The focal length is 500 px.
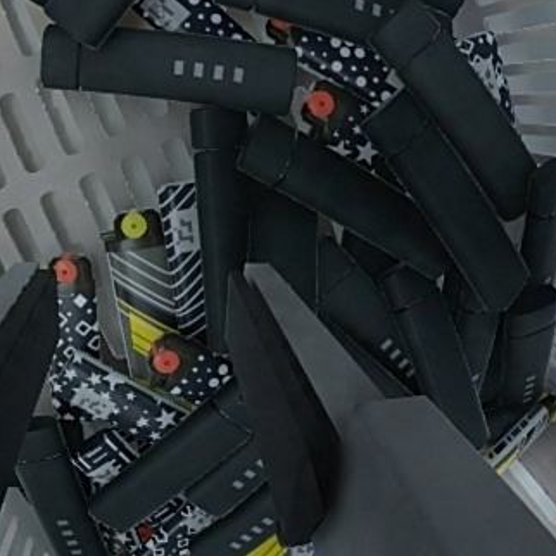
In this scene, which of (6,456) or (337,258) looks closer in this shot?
(6,456)

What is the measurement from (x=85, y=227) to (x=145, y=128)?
0.040m

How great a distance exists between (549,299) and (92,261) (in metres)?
0.166

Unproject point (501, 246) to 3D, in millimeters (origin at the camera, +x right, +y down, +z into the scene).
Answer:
(77, -9, 159)

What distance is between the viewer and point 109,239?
16.0 cm

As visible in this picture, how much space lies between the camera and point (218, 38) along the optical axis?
0.445ft

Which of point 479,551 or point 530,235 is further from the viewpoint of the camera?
point 530,235

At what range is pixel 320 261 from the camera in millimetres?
161

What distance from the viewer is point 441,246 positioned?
16.5 centimetres

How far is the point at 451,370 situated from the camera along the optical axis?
0.173m

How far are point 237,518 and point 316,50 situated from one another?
6.64 inches

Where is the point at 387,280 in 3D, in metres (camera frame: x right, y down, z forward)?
(0.038, 0.001, 0.168)

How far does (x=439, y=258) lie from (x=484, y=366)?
61 mm

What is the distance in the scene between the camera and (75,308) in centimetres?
16.0

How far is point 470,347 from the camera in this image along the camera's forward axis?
181 mm

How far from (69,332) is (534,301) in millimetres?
167

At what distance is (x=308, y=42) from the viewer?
148 mm

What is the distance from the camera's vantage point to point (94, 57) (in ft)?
0.436

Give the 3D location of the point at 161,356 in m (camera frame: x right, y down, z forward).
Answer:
(-0.037, 0.025, 0.154)

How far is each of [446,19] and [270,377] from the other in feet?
0.484
